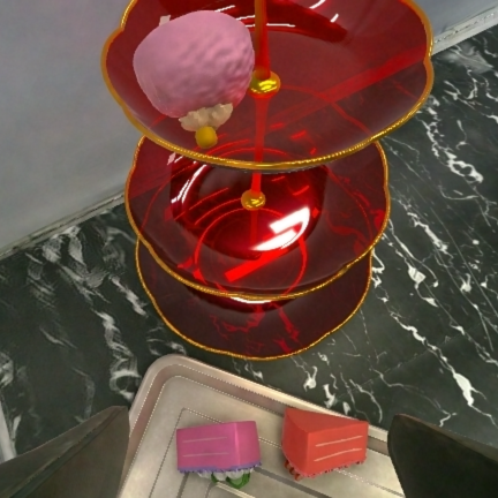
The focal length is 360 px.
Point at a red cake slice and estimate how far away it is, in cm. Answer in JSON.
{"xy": [315, 432], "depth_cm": 27.4}
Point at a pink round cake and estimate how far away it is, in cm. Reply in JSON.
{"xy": [197, 91], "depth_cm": 15.7}
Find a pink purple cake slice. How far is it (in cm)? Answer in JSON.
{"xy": [203, 443], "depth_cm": 29.8}
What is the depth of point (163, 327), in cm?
37.0
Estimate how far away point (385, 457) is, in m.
0.309
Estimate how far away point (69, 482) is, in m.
0.068
